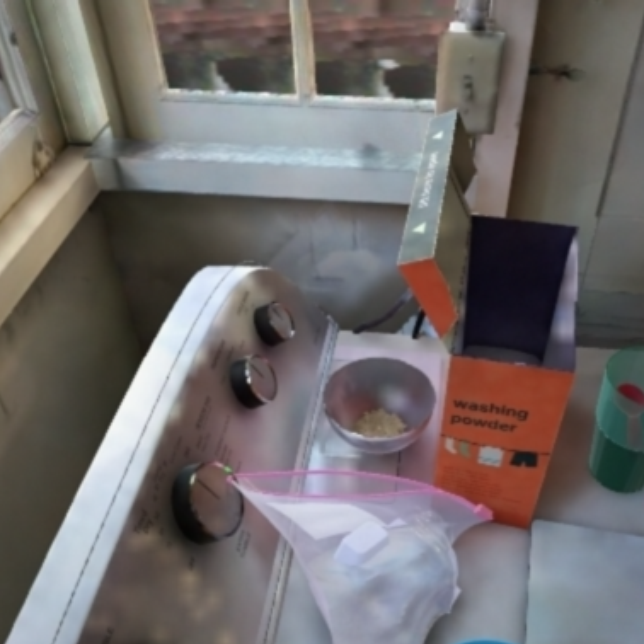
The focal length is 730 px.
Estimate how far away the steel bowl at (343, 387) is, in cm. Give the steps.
Physical span ≈ 12.0 cm
Opposite edges: (323, 405), (434, 405)
Span in pixels = 434 − 323 = 111 px
Distance = focal length × physical span / span in pixels = 730 × 12.0 / 111 = 78.9 cm
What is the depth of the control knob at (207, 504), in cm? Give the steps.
Physical span ≈ 6.5 cm
Opposite edges: (196, 463), (218, 541)
Span in pixels = √((218 − 196)² + (541 − 463)²) = 81 px
Distance = focal length × physical span / span in pixels = 730 × 6.5 / 81 = 58.6 cm
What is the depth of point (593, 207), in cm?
96.0
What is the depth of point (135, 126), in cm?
92.9
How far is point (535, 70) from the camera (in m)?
0.827
